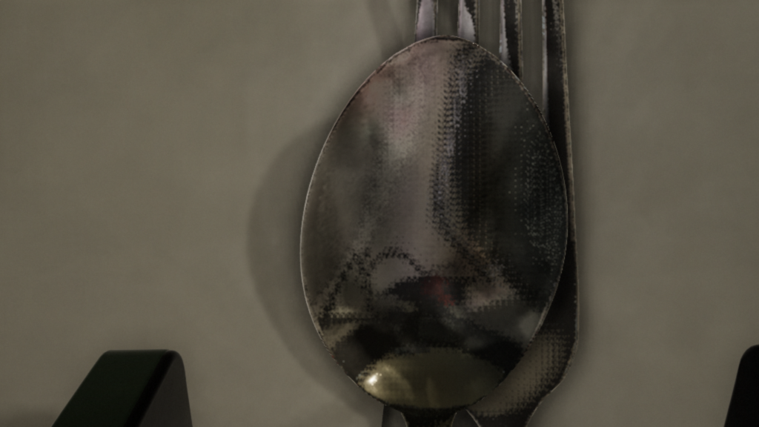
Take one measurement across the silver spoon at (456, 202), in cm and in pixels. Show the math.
True span ≈ 4.7 cm
Endpoints: (332, 356), (536, 104)
Apparent span = √((536 − 332)² + (356 − 104)²) = 324 px
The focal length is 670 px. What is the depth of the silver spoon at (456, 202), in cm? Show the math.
Distance = focal length × true span ÷ apparent span = 670 × 4.7 ÷ 324 = 9.7 cm
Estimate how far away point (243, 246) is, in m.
0.105
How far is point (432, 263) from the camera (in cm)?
10.2
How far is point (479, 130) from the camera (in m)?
0.089
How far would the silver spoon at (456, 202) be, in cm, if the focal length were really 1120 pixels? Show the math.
Distance = focal length × true span ÷ apparent span = 1120 × 4.7 ÷ 324 = 16.2 cm
